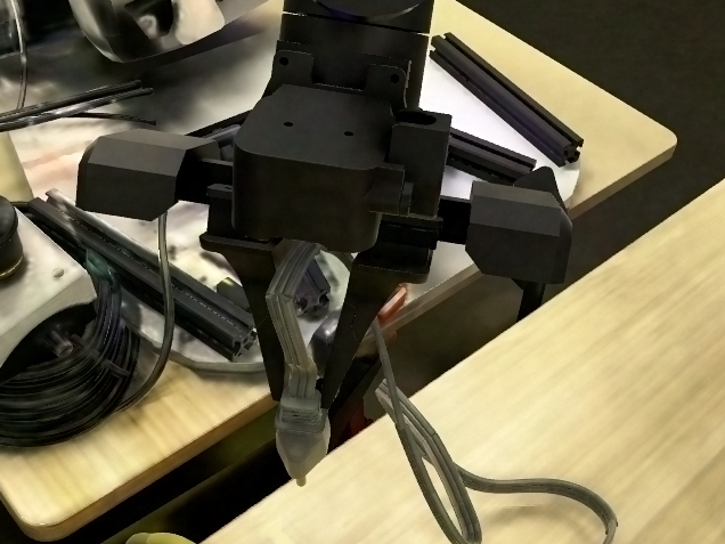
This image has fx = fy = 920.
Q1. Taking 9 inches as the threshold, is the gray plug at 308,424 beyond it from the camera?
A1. yes

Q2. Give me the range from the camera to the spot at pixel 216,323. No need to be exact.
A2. about 25 inches

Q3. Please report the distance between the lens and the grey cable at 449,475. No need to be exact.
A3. about 19 inches

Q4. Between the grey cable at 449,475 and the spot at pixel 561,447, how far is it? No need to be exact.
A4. about 6 inches

